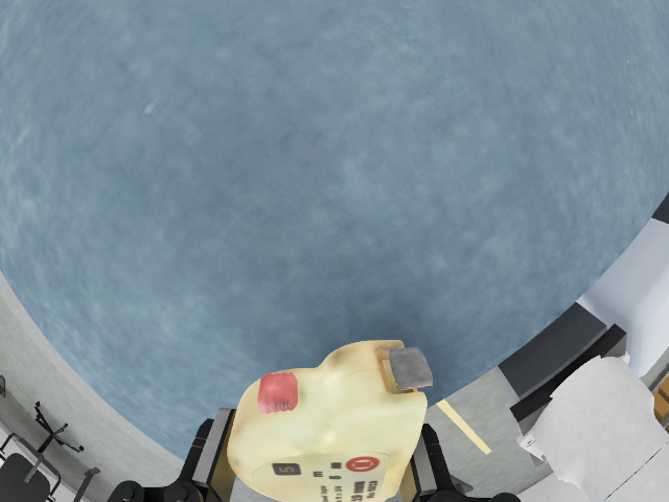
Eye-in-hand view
Which one is farther, camera-wise: the spot at (465, 300) or the spot at (393, 188)? Reply in plain English.
Of the spot at (465, 300) and the spot at (393, 188), the one sitting further away is the spot at (465, 300).
Which one is farther, camera-wise: the spot at (110, 368) or the spot at (302, 149)? Reply in plain English.
Of the spot at (110, 368) and the spot at (302, 149), the one sitting further away is the spot at (110, 368).
Give the depth of the spot at (260, 233) relative to the camera. (Unit: mm) Reply in plain English.
The estimated depth of the spot at (260, 233) from the camera is 189 mm.
Camera-to-spot at (421, 54) range? (Unit: mm) Reply in plain English.
In this image, the depth of the spot at (421, 54) is roughly 152 mm.
Tell me the distance from the viewpoint to the spot at (358, 263). (Unit: mm) Reply in plain English.
The distance from the camera to the spot at (358, 263) is 197 mm.
How far apart, point to point, are the spot at (393, 188) and the spot at (358, 263)? (Unit: mm) Reply in plain English.
In the real scene, the spot at (393, 188) and the spot at (358, 263) are separated by 55 mm, point to point.
What is the true 3D distance from the spot at (421, 54) to the spot at (260, 233)? (Unit: mm) Reply in plain English.
Taking depth into account, the spot at (421, 54) and the spot at (260, 233) are 158 mm apart.
